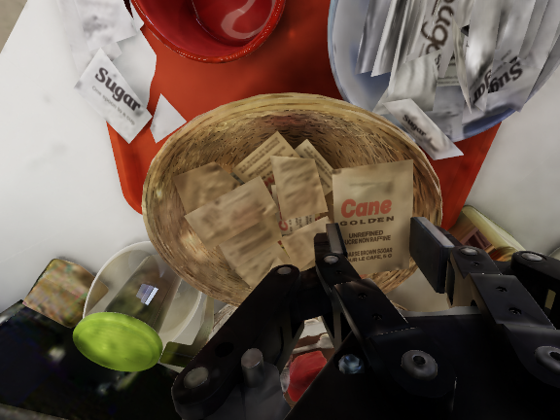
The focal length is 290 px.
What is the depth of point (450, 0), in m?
0.184
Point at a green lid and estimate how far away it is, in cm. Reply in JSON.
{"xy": [132, 351], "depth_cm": 28.5}
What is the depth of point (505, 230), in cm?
33.2
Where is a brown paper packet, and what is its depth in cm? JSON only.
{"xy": [389, 200], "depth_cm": 14.8}
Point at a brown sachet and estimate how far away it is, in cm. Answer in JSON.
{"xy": [210, 224], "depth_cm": 25.9}
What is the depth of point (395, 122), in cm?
23.3
